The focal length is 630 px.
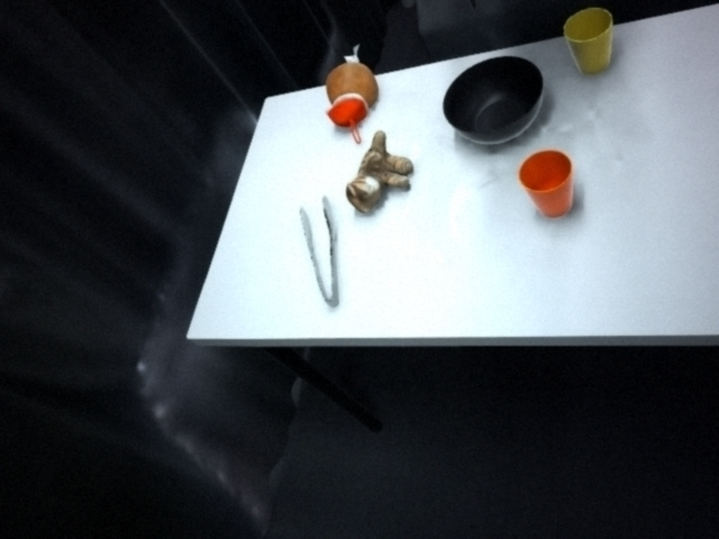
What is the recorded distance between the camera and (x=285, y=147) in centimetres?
133.7

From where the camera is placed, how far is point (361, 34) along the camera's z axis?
241.6 centimetres

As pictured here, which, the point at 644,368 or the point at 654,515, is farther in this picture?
the point at 644,368

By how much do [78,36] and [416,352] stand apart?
3.776ft

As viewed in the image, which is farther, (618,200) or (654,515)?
(654,515)

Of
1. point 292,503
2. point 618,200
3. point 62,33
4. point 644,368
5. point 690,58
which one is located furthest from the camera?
point 292,503

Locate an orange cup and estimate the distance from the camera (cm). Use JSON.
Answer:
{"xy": [546, 182], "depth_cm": 99.3}

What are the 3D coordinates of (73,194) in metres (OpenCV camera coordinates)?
(-0.556, -0.145, 1.234)

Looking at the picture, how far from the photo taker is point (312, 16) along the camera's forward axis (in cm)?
205.9

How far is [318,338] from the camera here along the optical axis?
105.7cm

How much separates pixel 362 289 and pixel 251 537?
96.5 centimetres

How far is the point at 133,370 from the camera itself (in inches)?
52.61

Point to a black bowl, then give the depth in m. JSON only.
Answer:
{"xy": [500, 103], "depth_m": 1.143}

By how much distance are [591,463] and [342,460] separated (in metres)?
0.651

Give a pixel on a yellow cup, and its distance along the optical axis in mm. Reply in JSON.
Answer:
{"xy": [586, 26], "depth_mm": 1078}

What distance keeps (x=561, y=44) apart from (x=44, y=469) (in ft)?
3.989

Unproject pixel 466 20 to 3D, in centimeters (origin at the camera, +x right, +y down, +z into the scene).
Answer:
(21.0, -48.7, 124.1)

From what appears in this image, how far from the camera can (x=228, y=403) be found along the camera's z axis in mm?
1615

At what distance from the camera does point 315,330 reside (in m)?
1.067

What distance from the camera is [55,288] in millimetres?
1180
